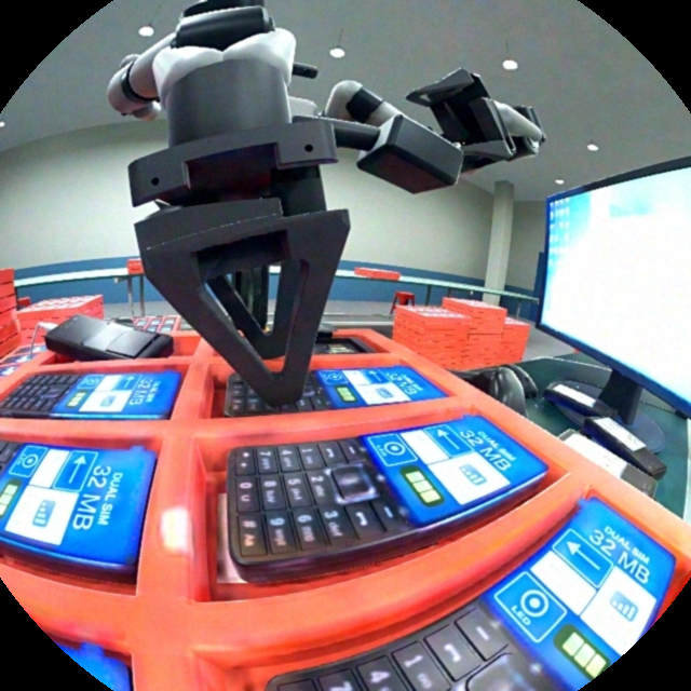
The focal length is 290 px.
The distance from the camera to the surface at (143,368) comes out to 13.5 cm.
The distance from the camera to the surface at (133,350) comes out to 15.5 cm.
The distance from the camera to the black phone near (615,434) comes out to 19.1 cm.
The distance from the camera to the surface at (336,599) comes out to 4.1 cm.
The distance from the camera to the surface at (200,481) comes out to 7.8 cm.
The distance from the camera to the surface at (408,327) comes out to 166.7 cm.
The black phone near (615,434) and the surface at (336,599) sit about 32.0 cm from each other.
